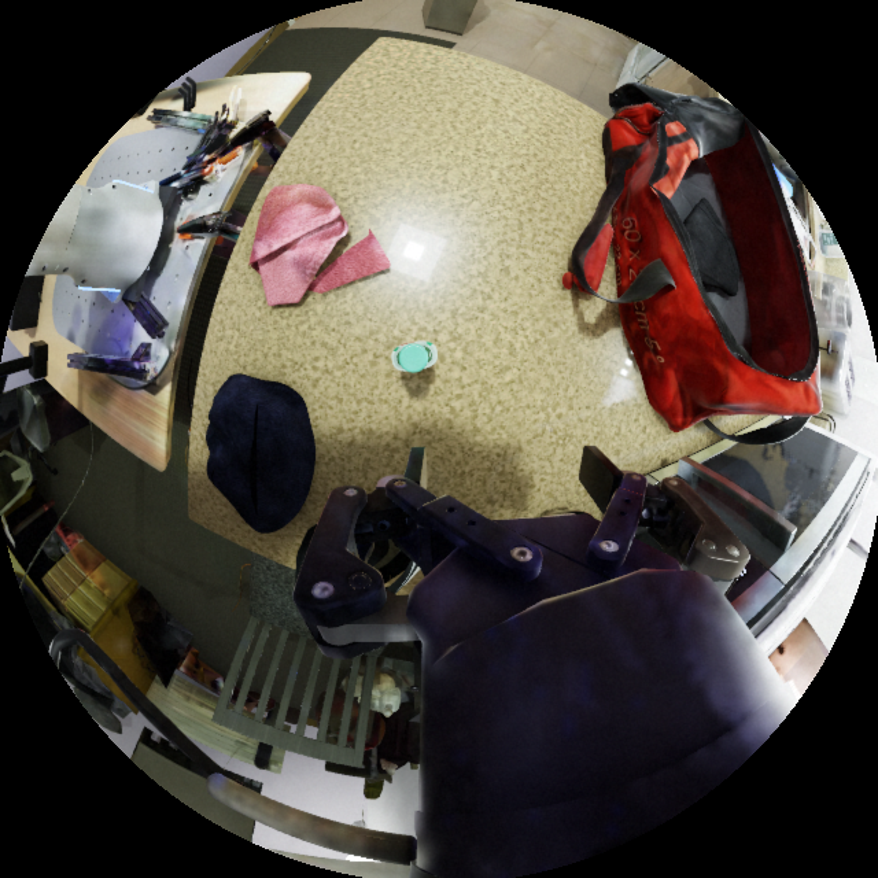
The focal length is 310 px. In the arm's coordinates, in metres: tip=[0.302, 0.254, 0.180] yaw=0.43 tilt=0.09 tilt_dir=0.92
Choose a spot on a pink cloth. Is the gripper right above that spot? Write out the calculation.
Pink cloth: at (295, 238)
Going straight down, the gripper lands at: (460, 392)
Gap right in the picture ≈ -0.176 m
Gap up in the picture ≈ 0.184 m
Picture right, in the arm's axes = (cos(yaw), sin(yaw)) = (cos(0.43), sin(0.43)) = (0.909, 0.417)
Picture up, in the arm's axes = (-sin(yaw), cos(yaw)) = (-0.417, 0.909)
Move = gap right * picture right + gap up * picture up = -0.176 * (0.909, 0.417) + 0.184 * (-0.417, 0.909) = (-0.237, 0.094) m
Target = tip + move = (0.302, 0.254) + (-0.237, 0.094) = (0.065, 0.348) m
Distance to move = sqrt((-0.237)^2 + 0.094^2) = 0.255 m
Lined up (within 0.02 m)? 0.255 >= 0.02, so no
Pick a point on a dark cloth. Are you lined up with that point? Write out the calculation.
Dark cloth: at (279, 467)
Going straight down, the gripper lands at: (460, 392)
Gap right in the picture ≈ -0.212 m
Gap up in the picture ≈ -0.068 m
Picture right, in the arm's axes = (cos(yaw), sin(yaw)) = (cos(0.43), sin(0.43)) = (0.909, 0.417)
Picture up, in the arm's axes = (-sin(yaw), cos(yaw)) = (-0.417, 0.909)
Move = gap right * picture right + gap up * picture up = -0.212 * (0.909, 0.417) + (-0.068) * (-0.417, 0.909) = (-0.164, -0.150) m
Target = tip + move = (0.302, 0.254) + (-0.164, -0.150) = (0.138, 0.104) m
Distance to move = sqrt((-0.164)^2 + (-0.150)^2) = 0.222 m
Lined up (within 0.02 m)? 0.222 >= 0.02, so no
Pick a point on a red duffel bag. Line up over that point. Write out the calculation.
Red duffel bag: at (703, 339)
Going straight down, the gripper lands at: (460, 392)
Gap right in the picture ≈ 0.235 m
Gap up in the picture ≈ 0.086 m
Picture right, in the arm's axes = (cos(yaw), sin(yaw)) = (cos(0.43), sin(0.43)) = (0.909, 0.417)
Picture up, in the arm's axes = (-sin(yaw), cos(yaw)) = (-0.417, 0.909)
Move = gap right * picture right + gap up * picture up = 0.235 * (0.909, 0.417) + 0.086 * (-0.417, 0.909) = (0.178, 0.176) m
Target = tip + move = (0.302, 0.254) + (0.178, 0.176) = (0.480, 0.430) m
Distance to move = sqrt(0.178^2 + 0.176^2) = 0.250 m
Lined up to begin with (within 0.02 m)? 0.250 >= 0.02, so no
